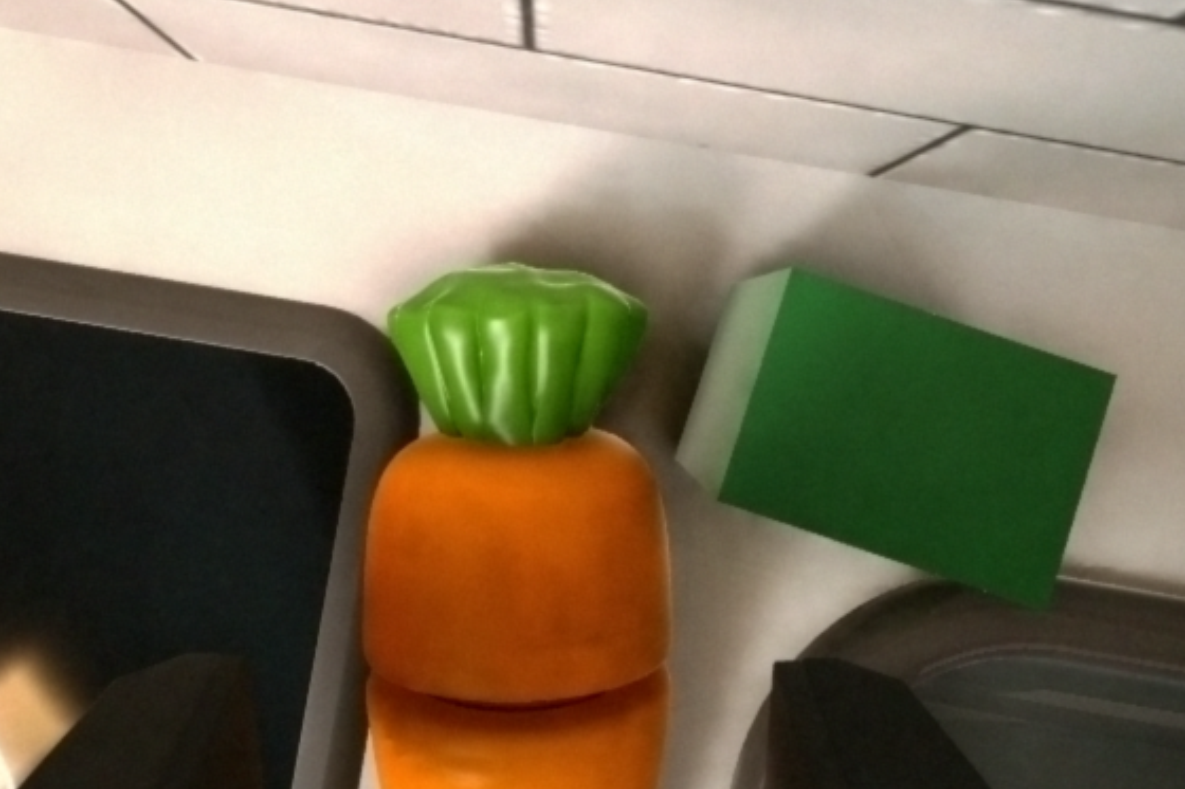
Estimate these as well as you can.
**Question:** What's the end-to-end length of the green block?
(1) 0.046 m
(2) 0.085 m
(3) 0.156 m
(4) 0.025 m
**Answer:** (1)

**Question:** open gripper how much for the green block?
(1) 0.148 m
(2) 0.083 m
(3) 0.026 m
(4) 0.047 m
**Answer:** (3)

